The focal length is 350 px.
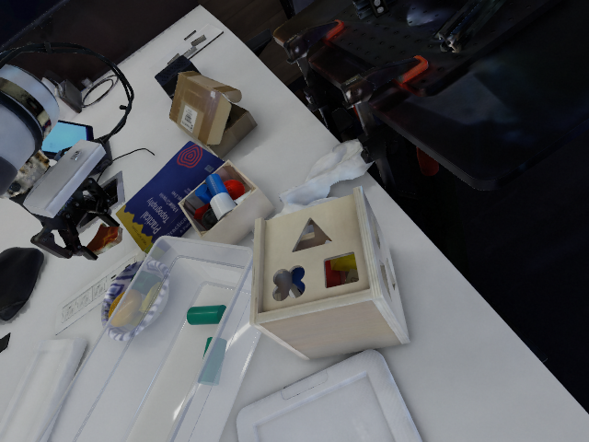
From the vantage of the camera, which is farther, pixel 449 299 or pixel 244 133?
pixel 244 133

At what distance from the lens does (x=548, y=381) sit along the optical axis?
1.139ft

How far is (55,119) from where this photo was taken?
46.3cm

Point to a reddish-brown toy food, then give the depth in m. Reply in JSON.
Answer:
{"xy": [105, 241], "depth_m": 0.647}

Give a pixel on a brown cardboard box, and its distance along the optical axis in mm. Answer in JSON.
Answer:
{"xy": [205, 111], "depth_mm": 802}

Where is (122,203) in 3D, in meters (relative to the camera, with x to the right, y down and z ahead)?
(-0.441, -0.046, 0.900)

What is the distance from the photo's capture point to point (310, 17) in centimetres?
70.0

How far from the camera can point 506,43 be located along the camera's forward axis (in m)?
0.420

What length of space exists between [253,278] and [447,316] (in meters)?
0.237

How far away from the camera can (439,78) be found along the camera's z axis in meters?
0.420

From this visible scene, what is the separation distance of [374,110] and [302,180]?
0.747ft

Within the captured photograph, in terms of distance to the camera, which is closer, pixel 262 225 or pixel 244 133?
pixel 262 225

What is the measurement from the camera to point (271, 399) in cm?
44.3

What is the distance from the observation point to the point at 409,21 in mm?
516

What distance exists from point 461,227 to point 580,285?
0.498 metres

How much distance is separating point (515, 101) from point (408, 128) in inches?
4.30

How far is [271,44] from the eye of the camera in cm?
216.0

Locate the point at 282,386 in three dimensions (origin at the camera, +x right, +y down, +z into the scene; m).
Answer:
(-0.016, 0.216, 0.458)

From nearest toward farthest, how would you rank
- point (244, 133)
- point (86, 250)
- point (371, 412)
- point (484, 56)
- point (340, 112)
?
point (371, 412), point (484, 56), point (86, 250), point (244, 133), point (340, 112)
